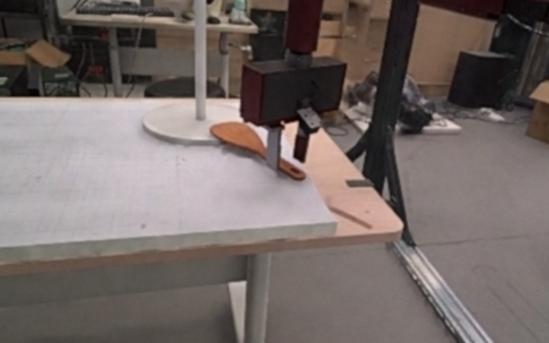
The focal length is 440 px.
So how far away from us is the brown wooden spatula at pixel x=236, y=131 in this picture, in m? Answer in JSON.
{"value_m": 0.8}
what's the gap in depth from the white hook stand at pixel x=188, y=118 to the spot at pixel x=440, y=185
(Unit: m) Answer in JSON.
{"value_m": 1.3}
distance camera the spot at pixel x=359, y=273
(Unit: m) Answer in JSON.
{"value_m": 1.5}
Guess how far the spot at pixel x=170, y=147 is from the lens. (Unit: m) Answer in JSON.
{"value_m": 0.7}
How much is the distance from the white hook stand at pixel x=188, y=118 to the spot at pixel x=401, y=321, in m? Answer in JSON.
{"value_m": 0.9}
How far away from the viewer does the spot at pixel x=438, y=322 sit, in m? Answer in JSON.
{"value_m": 1.3}
